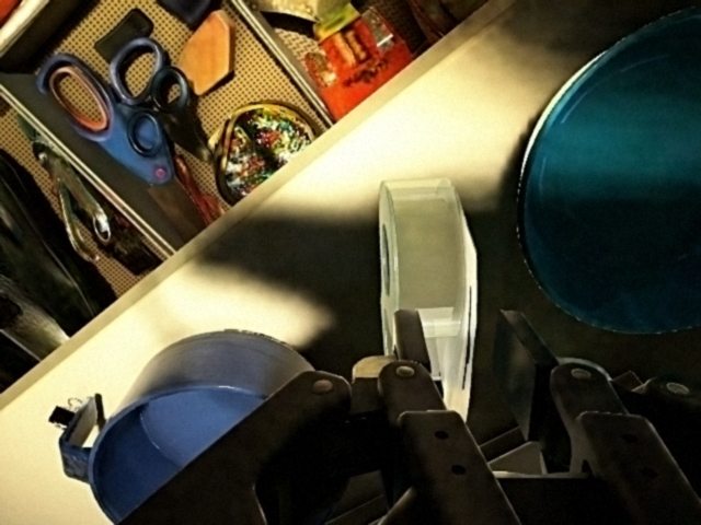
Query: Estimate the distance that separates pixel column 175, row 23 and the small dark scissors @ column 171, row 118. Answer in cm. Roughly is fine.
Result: Around 7 cm.
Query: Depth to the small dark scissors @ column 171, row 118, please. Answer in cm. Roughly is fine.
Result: Around 38 cm.
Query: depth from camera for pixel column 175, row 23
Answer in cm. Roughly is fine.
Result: Around 38 cm.
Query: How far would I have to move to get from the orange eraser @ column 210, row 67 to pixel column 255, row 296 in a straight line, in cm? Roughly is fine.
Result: Around 20 cm.
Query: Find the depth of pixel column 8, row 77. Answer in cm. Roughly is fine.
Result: Around 36 cm.
